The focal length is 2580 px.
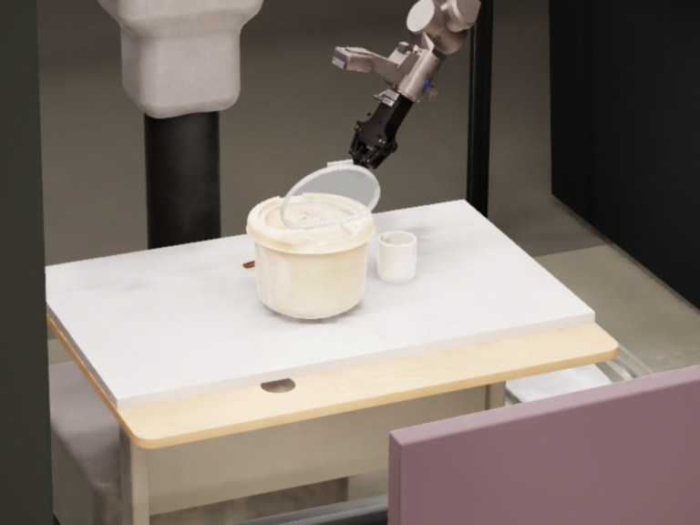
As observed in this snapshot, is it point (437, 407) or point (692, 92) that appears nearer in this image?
point (437, 407)

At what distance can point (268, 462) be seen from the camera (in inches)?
165.35

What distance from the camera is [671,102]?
5.602m

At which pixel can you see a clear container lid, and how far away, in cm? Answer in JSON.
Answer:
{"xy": [321, 199], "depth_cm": 396.6}

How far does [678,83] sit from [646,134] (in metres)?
0.221

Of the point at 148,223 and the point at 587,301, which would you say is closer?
the point at 148,223

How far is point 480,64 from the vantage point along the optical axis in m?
5.886

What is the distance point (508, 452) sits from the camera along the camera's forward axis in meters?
2.515

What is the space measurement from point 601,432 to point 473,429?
14.7cm

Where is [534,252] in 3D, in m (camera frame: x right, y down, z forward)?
(0.432, -0.022, 6.026)

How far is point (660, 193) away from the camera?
5.741 metres

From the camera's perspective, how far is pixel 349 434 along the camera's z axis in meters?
4.241

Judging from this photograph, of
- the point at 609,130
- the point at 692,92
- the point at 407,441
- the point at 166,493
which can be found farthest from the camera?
the point at 609,130

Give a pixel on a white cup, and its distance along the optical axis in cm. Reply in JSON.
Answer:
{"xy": [400, 259], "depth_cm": 419.1}

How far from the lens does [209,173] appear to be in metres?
4.421

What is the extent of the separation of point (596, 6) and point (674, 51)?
0.358m

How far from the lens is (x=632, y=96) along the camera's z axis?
18.935 feet

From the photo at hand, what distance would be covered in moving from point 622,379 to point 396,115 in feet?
4.892

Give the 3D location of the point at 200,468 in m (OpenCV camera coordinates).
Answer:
(-0.240, 0.331, 4.154)
